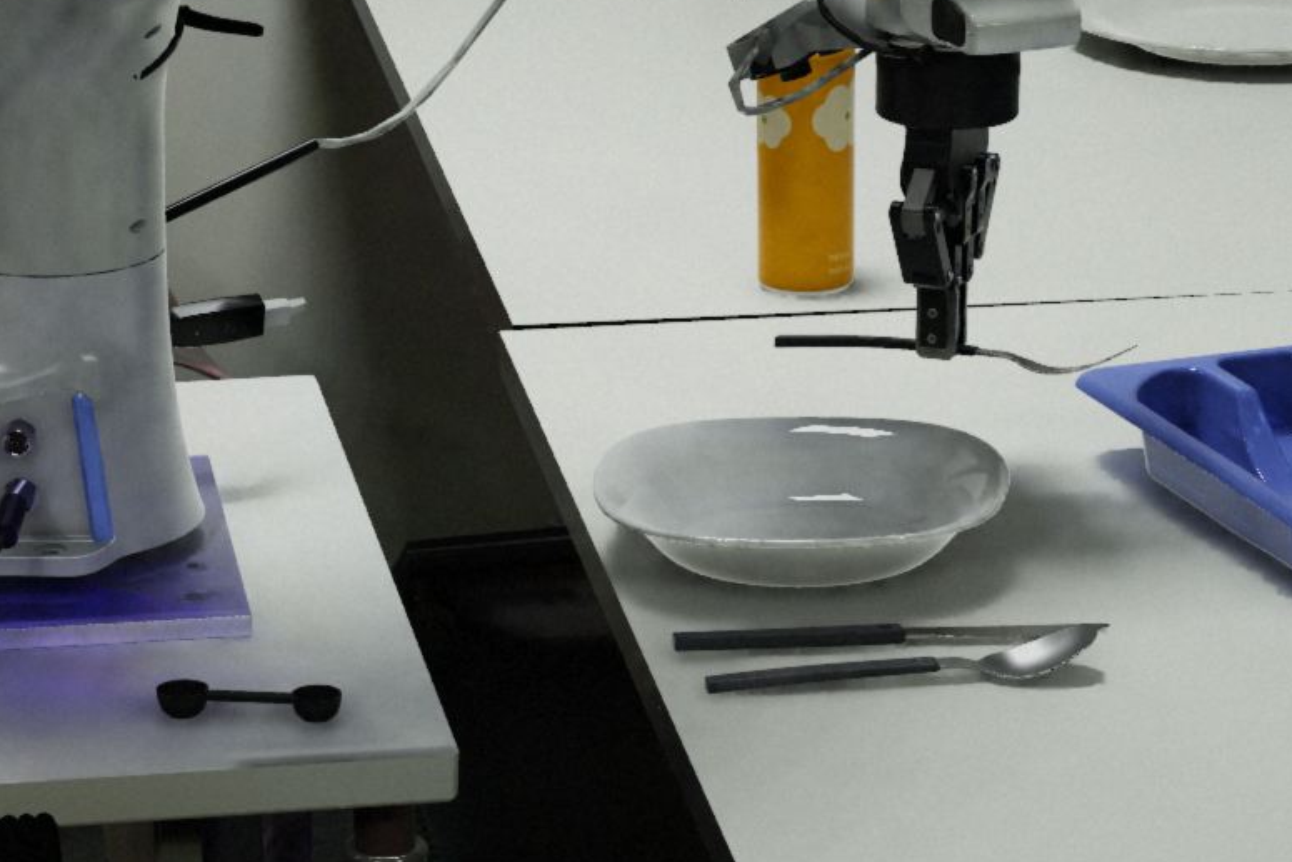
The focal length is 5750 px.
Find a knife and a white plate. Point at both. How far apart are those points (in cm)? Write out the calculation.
Knife: at (789, 636), depth ≈ 280.3 cm
White plate: at (1191, 17), depth ≈ 403.1 cm
Difference in the image plane ≈ 50.2 cm
Depth difference = 403.1 − 280.3 = 122.8 cm
Distance = √(difference in the image plane² + depth difference²) = √(50.2² + 122.8²) = 132.7 cm
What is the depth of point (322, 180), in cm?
487.3
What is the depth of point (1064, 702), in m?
2.732
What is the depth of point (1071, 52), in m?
3.967
